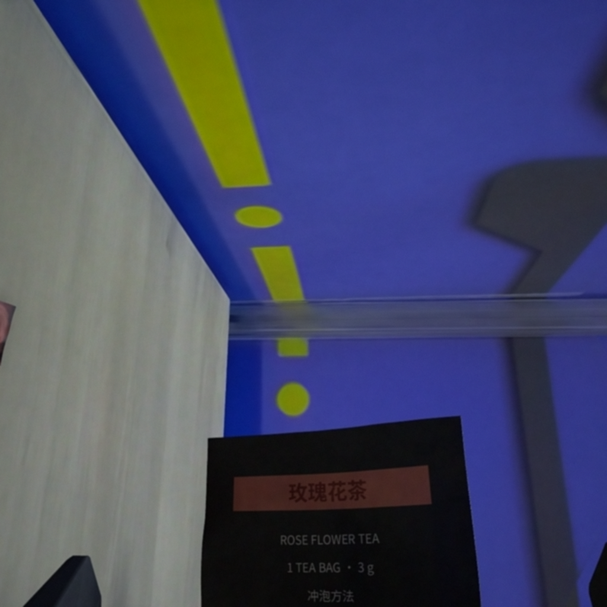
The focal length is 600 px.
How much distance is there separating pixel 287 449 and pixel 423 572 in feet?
0.172

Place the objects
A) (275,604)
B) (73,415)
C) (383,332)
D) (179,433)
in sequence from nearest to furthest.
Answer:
(275,604)
(73,415)
(179,433)
(383,332)

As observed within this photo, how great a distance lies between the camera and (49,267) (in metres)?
0.256

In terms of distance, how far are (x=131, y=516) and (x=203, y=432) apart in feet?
0.512

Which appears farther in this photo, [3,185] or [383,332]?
[383,332]

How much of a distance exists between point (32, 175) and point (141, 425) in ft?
0.556

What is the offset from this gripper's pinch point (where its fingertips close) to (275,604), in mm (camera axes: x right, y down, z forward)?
(-15, 39, 66)

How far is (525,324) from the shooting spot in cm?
60.1

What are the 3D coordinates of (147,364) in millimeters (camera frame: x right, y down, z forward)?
(-97, 38, 370)

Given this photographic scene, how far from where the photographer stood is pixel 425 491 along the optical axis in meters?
0.168

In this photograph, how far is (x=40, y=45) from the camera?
0.832 feet

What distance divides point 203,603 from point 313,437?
59mm

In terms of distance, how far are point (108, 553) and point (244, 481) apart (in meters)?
0.164

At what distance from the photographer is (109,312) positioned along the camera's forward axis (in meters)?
0.316

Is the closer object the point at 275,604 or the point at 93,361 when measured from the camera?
the point at 275,604

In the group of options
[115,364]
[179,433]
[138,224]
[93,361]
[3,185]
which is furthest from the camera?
[179,433]

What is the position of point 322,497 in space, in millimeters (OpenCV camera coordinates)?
(6, 57, 176)

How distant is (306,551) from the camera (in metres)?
0.173

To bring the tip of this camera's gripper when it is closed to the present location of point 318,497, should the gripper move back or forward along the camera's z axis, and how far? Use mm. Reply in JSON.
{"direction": "forward", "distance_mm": 71}

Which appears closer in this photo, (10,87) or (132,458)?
(10,87)

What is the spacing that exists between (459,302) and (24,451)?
0.471m

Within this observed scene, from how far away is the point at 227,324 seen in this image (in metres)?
0.594

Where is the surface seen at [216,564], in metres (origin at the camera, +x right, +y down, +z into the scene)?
(-0.026, 0.079, 0.180)

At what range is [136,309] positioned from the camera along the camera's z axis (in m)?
0.354

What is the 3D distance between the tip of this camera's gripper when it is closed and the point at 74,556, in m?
0.047

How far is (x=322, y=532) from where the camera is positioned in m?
0.173

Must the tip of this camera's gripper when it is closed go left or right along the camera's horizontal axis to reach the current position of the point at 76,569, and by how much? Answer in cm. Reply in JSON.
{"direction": "left", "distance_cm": 4.4}
